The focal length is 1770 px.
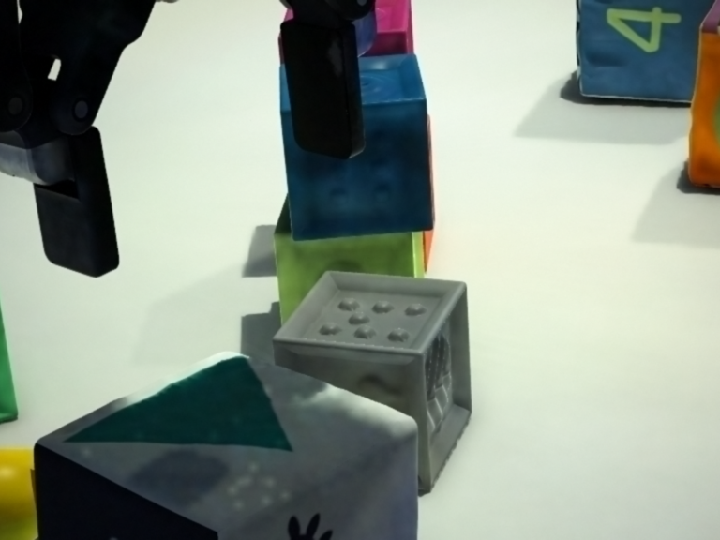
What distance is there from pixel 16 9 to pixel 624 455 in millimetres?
311

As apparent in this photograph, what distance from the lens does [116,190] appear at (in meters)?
0.88

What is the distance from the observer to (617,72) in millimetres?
929

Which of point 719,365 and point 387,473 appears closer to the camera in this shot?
point 387,473

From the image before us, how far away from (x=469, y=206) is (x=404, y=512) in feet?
1.12

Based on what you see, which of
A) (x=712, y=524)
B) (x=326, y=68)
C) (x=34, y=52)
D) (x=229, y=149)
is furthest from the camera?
(x=229, y=149)

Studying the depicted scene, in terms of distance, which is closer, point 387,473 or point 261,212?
point 387,473

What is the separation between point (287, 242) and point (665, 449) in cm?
16.6

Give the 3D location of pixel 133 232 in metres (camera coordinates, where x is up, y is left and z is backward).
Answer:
(0.017, 0.106, -0.826)

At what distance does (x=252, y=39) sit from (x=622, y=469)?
0.54 meters

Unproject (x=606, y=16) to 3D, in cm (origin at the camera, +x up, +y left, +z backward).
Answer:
(13.2, -12.8, -91.9)

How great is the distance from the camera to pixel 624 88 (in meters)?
0.93

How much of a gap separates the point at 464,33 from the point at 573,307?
0.38m

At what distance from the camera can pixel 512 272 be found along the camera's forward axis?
2.491 feet

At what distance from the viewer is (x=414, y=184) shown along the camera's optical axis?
2.180 ft

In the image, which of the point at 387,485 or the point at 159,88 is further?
the point at 159,88

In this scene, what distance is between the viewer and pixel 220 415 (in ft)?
1.63

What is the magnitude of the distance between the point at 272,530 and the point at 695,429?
0.22 m

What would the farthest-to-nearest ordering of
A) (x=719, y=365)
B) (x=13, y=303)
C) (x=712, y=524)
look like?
(x=13, y=303), (x=719, y=365), (x=712, y=524)

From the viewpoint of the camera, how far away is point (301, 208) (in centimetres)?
66.5

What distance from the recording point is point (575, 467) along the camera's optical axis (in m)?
0.61

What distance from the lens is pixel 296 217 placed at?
2.184 feet

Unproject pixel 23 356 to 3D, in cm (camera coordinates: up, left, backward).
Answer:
(-3.5, 13.7, -71.8)
